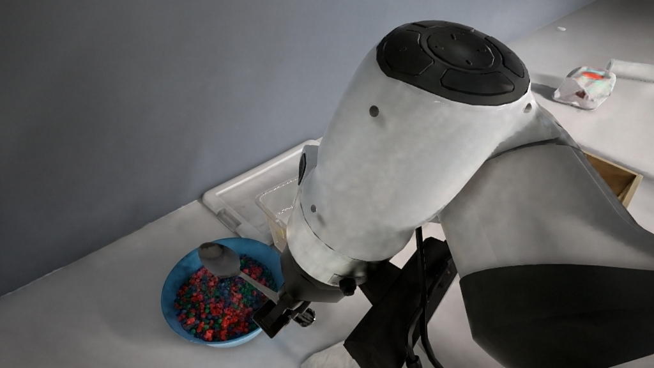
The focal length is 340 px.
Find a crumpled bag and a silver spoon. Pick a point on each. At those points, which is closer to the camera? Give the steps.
Crumpled bag: at (591, 80), depth ≈ 116.7 cm
Silver spoon: at (213, 263), depth ≈ 48.8 cm
Compare the depths: 48.8 < 116.7
Closer to the camera: silver spoon
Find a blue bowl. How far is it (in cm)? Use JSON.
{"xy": [175, 281], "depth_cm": 49.7}
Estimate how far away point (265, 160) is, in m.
0.81
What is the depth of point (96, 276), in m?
0.56
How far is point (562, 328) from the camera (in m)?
0.14
